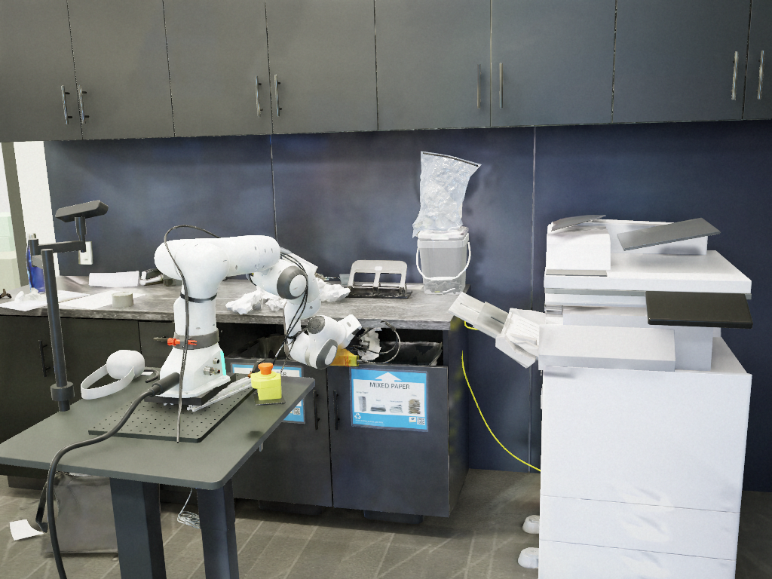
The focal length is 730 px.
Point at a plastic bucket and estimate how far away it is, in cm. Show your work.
Position in the image: (444, 260)
Edges: (443, 239), (443, 294)
Size in pixels = 294 - 239 = 55 px
Real size ~ 23.1 cm
Depth = focal length * real size / size in pixels = 730 * 23.1 / 55 = 306.6 cm
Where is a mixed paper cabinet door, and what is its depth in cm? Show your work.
Position in the image: (381, 442)
Edges: (330, 440), (448, 439)
Size in pixels = sqrt((448 - 330)**2 + (440 - 439)**2) = 118 px
Real size ~ 45.6 cm
Depth = focal length * real size / size in pixels = 730 * 45.6 / 118 = 282.1 cm
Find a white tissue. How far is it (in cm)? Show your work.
Position in the image: (252, 304)
Edges: (227, 309), (263, 298)
Size in pixels = sqrt((263 - 227)**2 + (309 - 298)**2) = 38 px
Real size ~ 13.9 cm
Depth = focal length * real size / size in pixels = 730 * 13.9 / 38 = 267.0 cm
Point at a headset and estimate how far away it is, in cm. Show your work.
Position in the image: (130, 360)
Edges: (84, 398), (140, 352)
Size in pixels = sqrt((140 - 84)**2 + (398 - 352)**2) = 72 px
Real size ~ 22.3 cm
Depth = focal length * real size / size in pixels = 730 * 22.3 / 72 = 226.1 cm
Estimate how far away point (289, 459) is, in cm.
286.9
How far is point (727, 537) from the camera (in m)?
2.251
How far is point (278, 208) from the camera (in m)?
3.311
